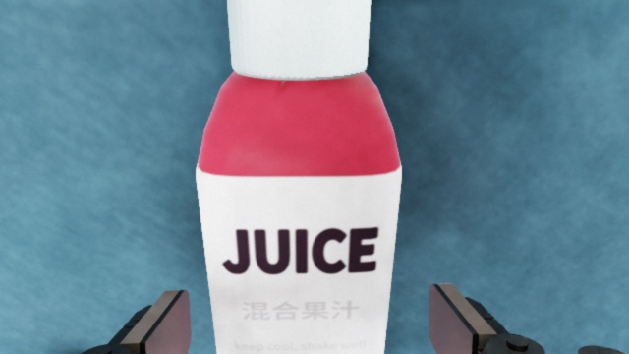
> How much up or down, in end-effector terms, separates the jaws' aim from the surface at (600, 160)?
Estimate: 52 millimetres up.
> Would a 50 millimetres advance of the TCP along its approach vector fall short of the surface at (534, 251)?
nope
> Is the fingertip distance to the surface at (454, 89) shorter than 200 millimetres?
yep
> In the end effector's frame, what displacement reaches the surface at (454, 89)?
Go 55 millimetres right, 79 millimetres up and 11 millimetres forward.
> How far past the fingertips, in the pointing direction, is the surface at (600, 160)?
The surface at (600, 160) is 20 millimetres ahead.
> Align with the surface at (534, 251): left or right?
My answer: right.
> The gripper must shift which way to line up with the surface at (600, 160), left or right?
The surface at (600, 160)? right.
